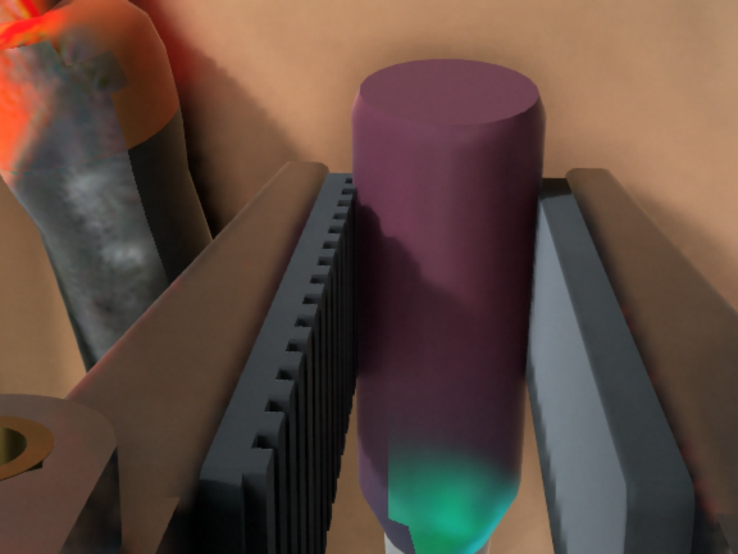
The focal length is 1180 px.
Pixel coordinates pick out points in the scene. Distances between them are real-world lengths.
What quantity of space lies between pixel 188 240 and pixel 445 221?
0.118ft

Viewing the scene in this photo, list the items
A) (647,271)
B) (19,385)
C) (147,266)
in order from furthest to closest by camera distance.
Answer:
(19,385), (147,266), (647,271)

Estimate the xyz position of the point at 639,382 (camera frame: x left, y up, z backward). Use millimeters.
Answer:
(-15, -6, -65)

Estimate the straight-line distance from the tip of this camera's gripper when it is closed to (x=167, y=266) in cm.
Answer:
3.0

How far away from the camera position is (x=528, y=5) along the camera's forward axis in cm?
12.1

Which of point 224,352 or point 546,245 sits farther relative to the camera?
point 546,245

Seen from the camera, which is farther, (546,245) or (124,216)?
(124,216)

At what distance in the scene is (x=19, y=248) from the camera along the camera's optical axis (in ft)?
0.479

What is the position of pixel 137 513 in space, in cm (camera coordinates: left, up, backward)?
(1.0, -1.0, -4.9)

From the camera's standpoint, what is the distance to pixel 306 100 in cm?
13.0

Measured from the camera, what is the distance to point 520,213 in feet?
0.343

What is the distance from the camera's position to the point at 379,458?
0.119 metres

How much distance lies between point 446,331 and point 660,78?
0.125 ft

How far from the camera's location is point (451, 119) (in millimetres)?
99

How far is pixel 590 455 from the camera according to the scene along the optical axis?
0.067 m

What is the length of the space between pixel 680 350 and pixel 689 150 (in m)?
0.065

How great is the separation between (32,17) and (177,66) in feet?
0.063

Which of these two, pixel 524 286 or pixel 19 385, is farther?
pixel 19 385

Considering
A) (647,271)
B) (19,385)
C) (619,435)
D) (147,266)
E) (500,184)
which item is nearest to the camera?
(619,435)

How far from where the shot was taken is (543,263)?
0.326ft

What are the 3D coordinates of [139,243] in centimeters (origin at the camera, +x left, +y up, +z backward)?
(2.4, 0.3, -12.2)

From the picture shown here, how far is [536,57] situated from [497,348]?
0.033m

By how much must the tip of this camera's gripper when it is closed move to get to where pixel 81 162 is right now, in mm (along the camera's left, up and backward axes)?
(35, 11, -2)

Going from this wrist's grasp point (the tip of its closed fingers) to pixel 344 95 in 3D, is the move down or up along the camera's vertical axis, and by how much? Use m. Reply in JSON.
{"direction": "up", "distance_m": 0.020}

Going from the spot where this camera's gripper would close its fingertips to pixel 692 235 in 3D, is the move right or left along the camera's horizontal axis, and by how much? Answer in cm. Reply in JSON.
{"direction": "right", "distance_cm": 2.9}

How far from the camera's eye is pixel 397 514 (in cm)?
12.0
